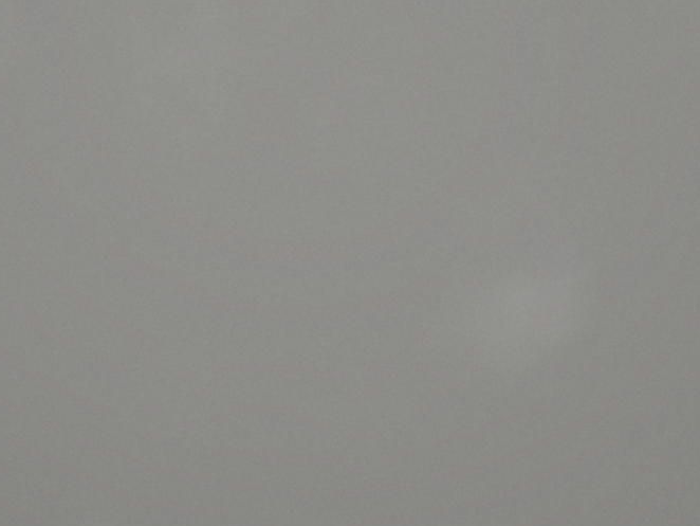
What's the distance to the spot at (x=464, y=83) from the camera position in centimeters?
About 45.1 centimetres.
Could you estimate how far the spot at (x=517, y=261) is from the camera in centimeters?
Around 48.2 centimetres.
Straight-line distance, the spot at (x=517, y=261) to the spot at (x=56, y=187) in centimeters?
Best guess: 21.3 centimetres.
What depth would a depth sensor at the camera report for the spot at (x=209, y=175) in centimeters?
Close to 51.9 centimetres.
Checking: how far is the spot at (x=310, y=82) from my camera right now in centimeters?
I'd estimate 47.6 centimetres.
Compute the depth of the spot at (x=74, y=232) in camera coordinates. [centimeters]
Looks like 56.8 centimetres.
